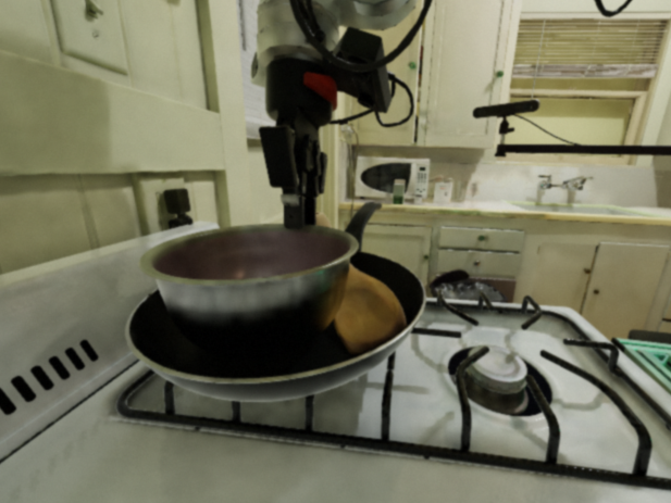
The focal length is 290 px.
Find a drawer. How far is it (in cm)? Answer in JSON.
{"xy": [455, 259], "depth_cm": 162.9}
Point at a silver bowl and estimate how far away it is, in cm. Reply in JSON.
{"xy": [235, 275], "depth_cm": 32.5}
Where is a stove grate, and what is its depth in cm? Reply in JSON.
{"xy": [551, 454], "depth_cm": 19.4}
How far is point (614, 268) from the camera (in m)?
1.570
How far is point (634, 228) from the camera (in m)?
1.515
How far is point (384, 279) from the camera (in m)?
0.367
